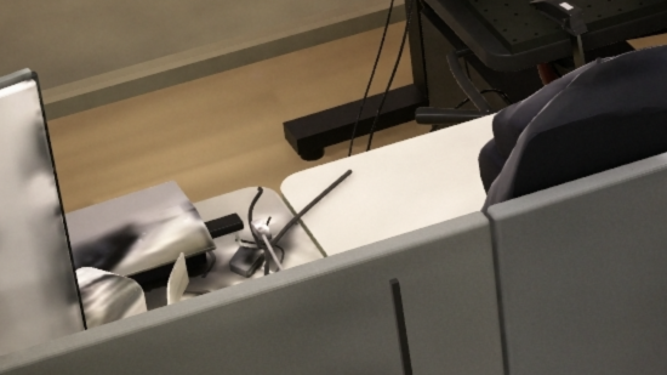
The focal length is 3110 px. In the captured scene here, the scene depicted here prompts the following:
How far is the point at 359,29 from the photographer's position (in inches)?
220.73

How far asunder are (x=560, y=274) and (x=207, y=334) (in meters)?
0.37

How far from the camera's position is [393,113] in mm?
5261

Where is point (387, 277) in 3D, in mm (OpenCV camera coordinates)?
(52, 86, 2997)

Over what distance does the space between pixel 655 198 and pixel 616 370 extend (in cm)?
19.8

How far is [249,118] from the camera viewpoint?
212.69 inches

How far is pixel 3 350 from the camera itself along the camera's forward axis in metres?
3.36

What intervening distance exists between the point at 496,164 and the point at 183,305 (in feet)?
1.34

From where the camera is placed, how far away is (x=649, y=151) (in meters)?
3.07

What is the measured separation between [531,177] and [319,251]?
0.72 metres

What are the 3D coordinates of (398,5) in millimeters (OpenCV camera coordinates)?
(117, -328, 5611)

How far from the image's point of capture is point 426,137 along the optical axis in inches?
154.06

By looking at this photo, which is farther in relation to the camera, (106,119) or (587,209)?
(106,119)

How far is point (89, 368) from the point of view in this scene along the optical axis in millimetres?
2921

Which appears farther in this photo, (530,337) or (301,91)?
(301,91)

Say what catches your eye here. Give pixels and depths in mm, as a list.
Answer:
- black rectangular block [232,219]: 3779 mm
- black backpack [640,120]: 3052 mm

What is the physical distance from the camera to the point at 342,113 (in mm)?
5267

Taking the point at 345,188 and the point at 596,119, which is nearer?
the point at 596,119
